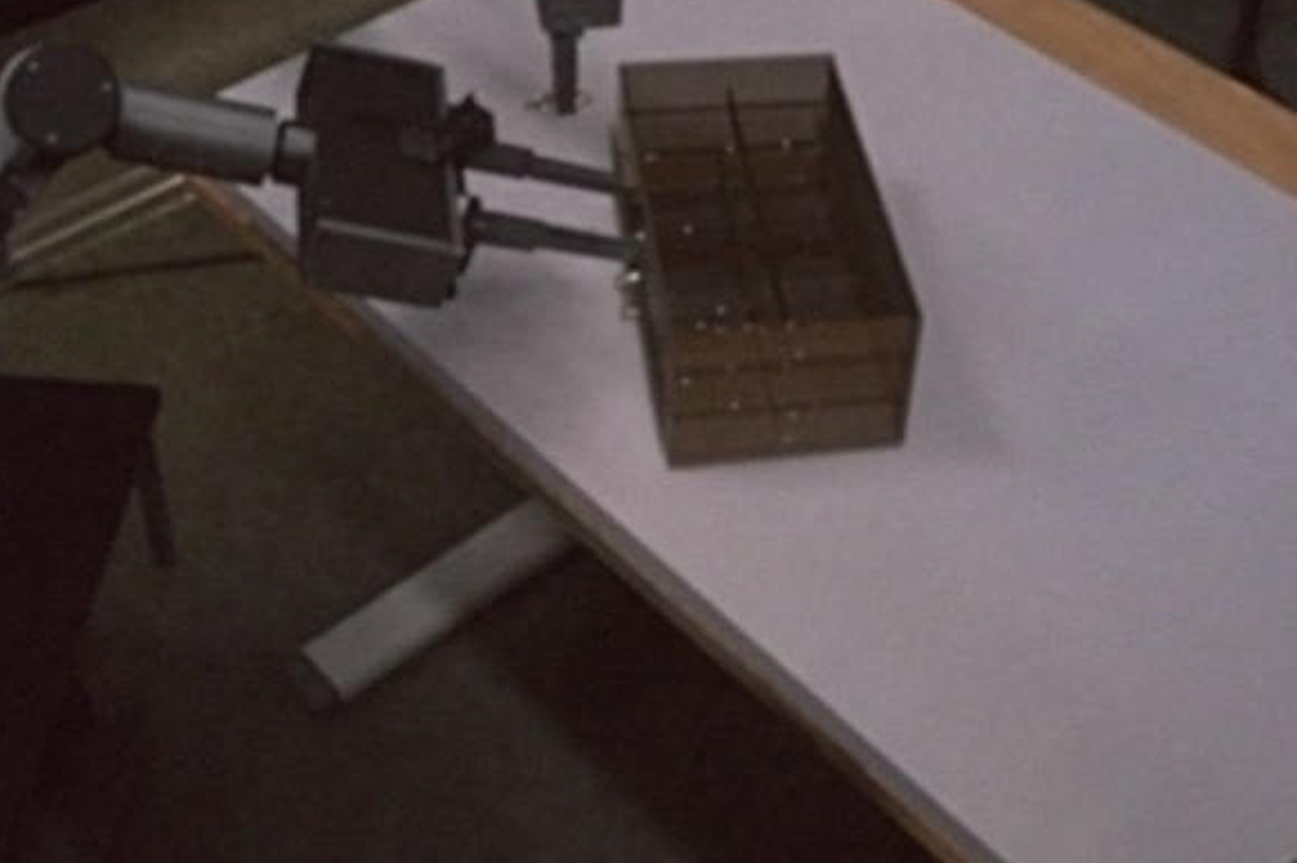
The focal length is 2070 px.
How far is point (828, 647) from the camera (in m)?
1.04
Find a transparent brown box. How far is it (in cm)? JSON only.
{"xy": [790, 338], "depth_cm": 107.4}
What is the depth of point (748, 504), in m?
1.11
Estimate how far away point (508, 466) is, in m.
1.17
